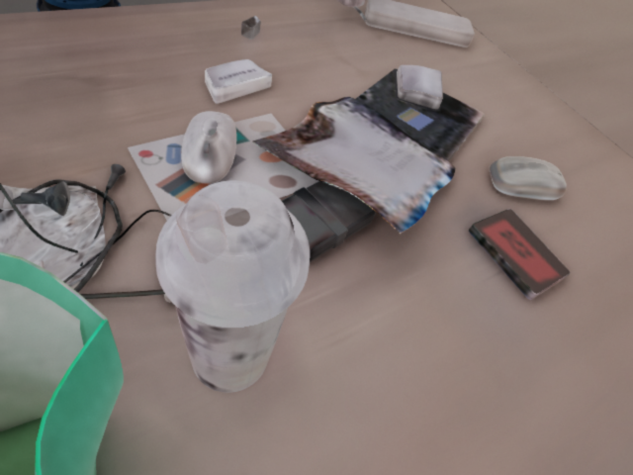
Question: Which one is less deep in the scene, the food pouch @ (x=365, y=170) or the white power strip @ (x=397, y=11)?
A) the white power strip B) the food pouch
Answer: B

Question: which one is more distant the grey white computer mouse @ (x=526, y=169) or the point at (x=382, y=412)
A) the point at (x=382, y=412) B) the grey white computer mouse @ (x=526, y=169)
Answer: B

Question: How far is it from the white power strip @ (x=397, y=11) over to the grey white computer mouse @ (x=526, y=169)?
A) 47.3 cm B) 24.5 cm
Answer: A

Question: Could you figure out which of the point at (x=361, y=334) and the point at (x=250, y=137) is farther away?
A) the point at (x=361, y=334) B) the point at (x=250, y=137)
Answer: B

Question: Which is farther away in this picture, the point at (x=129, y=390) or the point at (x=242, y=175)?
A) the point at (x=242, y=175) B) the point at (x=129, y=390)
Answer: A

